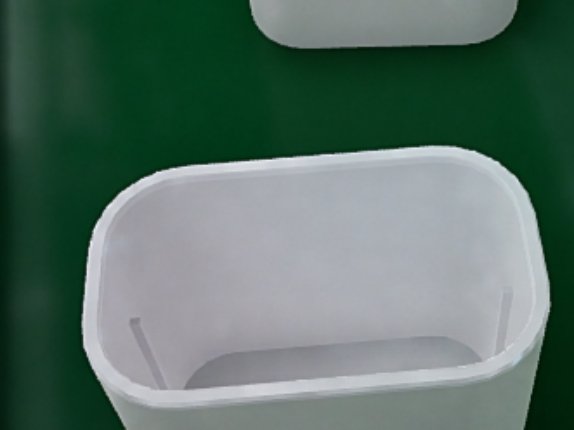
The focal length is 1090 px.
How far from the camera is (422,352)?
0.144 metres

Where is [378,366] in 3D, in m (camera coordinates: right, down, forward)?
(0.012, 0.020, 0.144)

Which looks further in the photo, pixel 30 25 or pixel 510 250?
pixel 30 25

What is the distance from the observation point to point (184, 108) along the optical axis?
6.86 inches

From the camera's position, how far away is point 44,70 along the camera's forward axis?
181mm

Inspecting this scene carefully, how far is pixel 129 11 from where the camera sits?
0.187m

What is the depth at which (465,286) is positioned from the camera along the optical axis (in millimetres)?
132

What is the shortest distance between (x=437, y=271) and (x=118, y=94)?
7.0 centimetres

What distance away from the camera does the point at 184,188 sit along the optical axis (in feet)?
0.378

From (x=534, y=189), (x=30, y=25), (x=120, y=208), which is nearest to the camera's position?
(x=120, y=208)

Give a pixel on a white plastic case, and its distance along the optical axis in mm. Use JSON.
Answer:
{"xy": [257, 311], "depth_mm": 138}

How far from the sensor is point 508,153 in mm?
164

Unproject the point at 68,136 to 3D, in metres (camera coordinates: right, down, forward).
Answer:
(-0.034, -0.012, 0.173)

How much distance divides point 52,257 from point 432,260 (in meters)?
0.060

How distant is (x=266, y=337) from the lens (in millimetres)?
144

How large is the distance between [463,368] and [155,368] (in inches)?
1.67

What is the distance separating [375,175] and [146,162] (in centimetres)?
6.3
